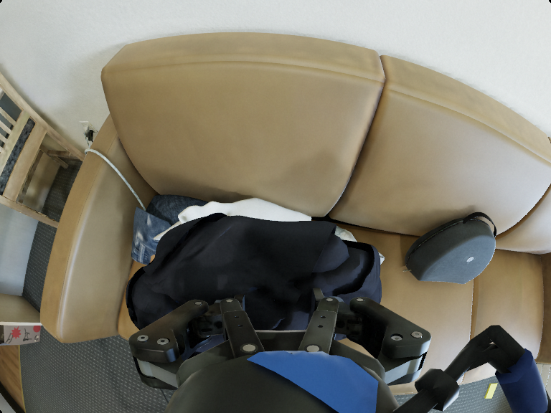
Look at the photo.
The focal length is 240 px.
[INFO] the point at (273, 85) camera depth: 35.9 cm
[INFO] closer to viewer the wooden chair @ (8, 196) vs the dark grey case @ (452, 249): the dark grey case
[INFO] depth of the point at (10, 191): 59.8 cm
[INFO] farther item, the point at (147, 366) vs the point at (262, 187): the point at (262, 187)
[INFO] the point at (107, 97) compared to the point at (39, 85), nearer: the point at (107, 97)
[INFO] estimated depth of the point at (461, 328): 53.1 cm
